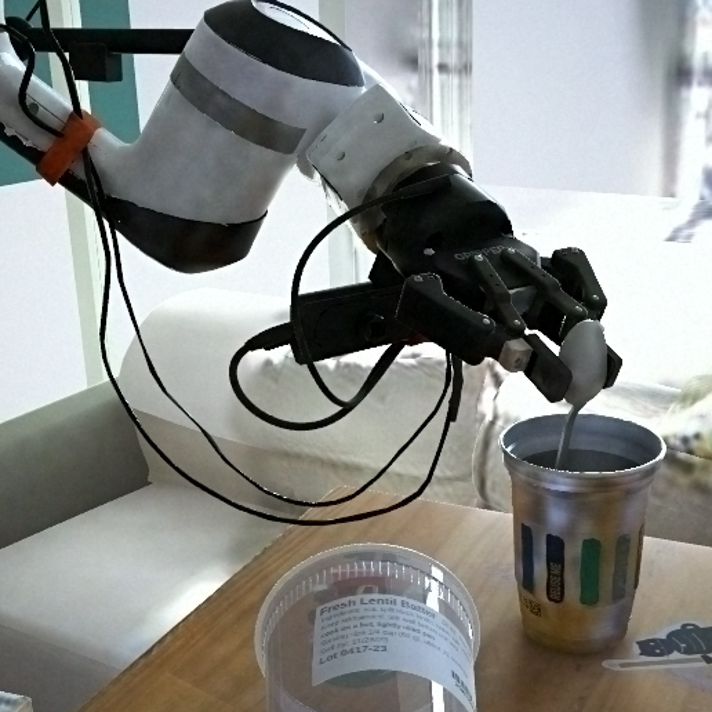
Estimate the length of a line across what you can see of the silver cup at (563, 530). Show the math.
Real span ≈ 14.5 cm
Endpoints: (540, 644), (588, 414)
Apparent span = √((588 - 540)² + (644 - 414)²) = 235 px
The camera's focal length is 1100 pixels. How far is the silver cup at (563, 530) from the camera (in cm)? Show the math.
Distance from the camera = focal length · real span / apparent span = 1100 · 14.5 / 235 = 67.9 cm
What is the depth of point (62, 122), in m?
0.694
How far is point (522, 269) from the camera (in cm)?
65.6
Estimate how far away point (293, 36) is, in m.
0.669
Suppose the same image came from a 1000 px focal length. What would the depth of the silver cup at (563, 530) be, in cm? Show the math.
Distance from the camera = focal length · real span / apparent span = 1000 · 14.5 / 235 = 61.7 cm
